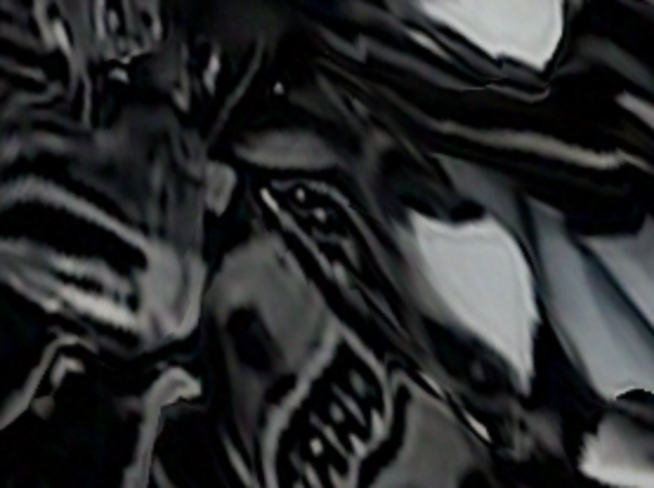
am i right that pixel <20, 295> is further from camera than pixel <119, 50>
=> no
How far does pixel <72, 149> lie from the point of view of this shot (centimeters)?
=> 21.2
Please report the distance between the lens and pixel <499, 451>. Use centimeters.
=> 17.2
